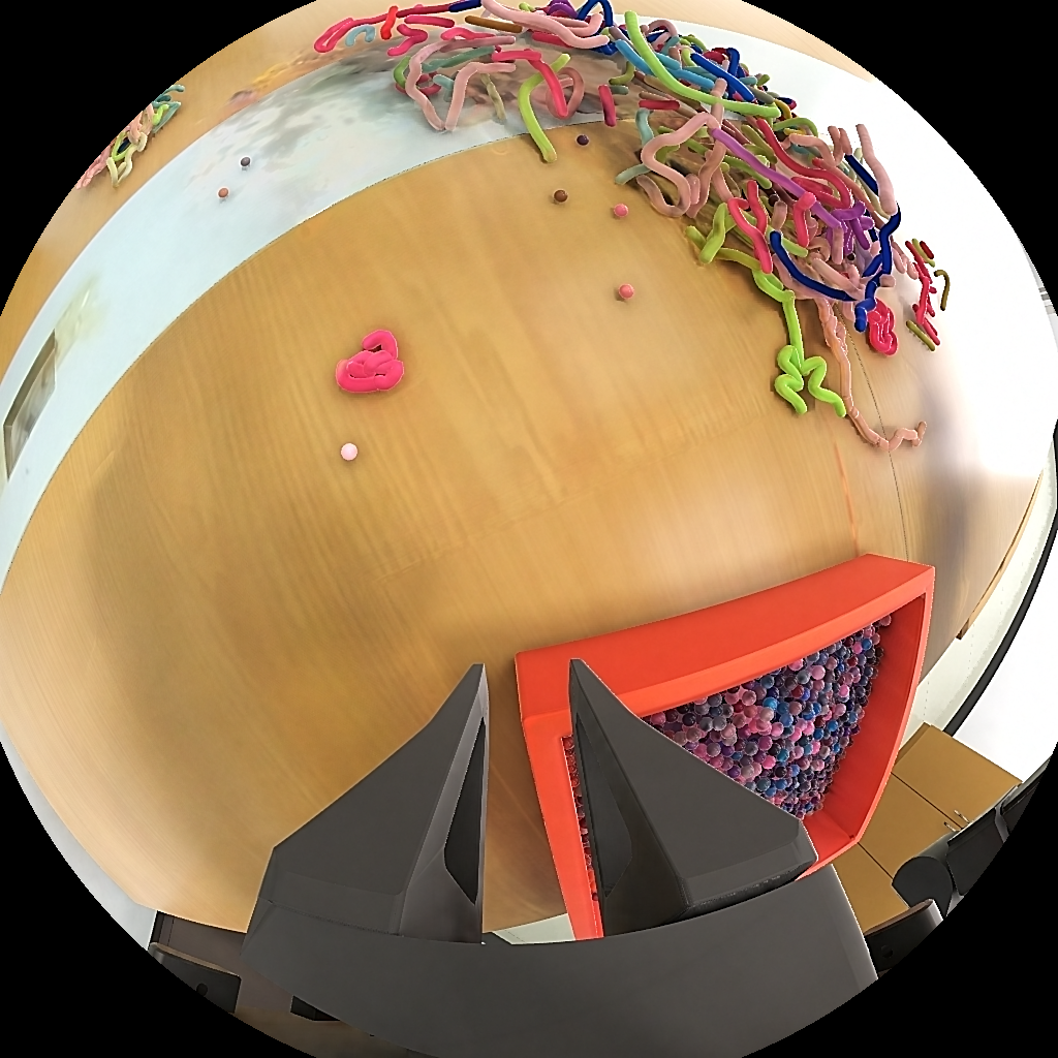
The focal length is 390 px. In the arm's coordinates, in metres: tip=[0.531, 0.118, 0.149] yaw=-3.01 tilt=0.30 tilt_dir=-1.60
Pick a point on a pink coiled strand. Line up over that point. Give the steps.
Pink coiled strand: pixel (375, 363)
Spot straight below the gripper: (516, 604)
Error right in the image: about -0.056 m
Error up in the image: about 0.109 m
Image right, in the arm's axes = (cos(yaw), sin(yaw)) = (cos(-3.01), sin(-3.01)) = (-0.991, -0.131)
Image up, in the arm's axes = (-sin(yaw), cos(yaw)) = (0.131, -0.991)
Move = error right * image right + error up * image up = -0.056 * (-0.991, -0.131) + 0.109 * (0.131, -0.991) = (0.070, -0.101) m
Goal = tip + move = (0.531, 0.118) + (0.070, -0.101) = (0.601, 0.017) m
Length of the move = sqrt(0.070^2 + (-0.101)^2) = 0.123 m
Lined up already (within 0.02 m)? 0.123 >= 0.02, so no
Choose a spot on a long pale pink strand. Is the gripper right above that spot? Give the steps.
Long pale pink strand: pixel (837, 332)
Spot straight below the gripper: (516, 604)
Error right in the image: about 0.201 m
Error up in the image: about 0.146 m
Image right, in the arm's axes = (cos(yaw), sin(yaw)) = (cos(-3.01), sin(-3.01)) = (-0.991, -0.131)
Image up, in the arm's axes = (-sin(yaw), cos(yaw)) = (0.131, -0.991)
Move = error right * image right + error up * image up = 0.201 * (-0.991, -0.131) + 0.146 * (0.131, -0.991) = (-0.180, -0.171) m
Goal = tip + move = (0.531, 0.118) + (-0.180, -0.171) = (0.351, -0.053) m
Length of the move = sqrt((-0.180)^2 + (-0.171)^2) = 0.248 m
Lined up (within 0.02 m)? 0.248 >= 0.02, so no
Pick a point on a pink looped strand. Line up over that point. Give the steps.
Pink looped strand: pixel (882, 313)
Spot straight below the gripper: (516, 604)
Error right in the image: about 0.258 m
Error up in the image: about 0.172 m
Image right, in the arm's axes = (cos(yaw), sin(yaw)) = (cos(-3.01), sin(-3.01)) = (-0.991, -0.131)
Image up, in the arm's axes = (-sin(yaw), cos(yaw)) = (0.131, -0.991)
Move = error right * image right + error up * image up = 0.258 * (-0.991, -0.131) + 0.172 * (0.131, -0.991) = (-0.233, -0.204) m
Goal = tip + move = (0.531, 0.118) + (-0.233, -0.204) = (0.298, -0.086) m
Length of the move = sqrt((-0.233)^2 + (-0.204)^2) = 0.310 m
Lined up already (within 0.02 m)? 0.310 >= 0.02, so no
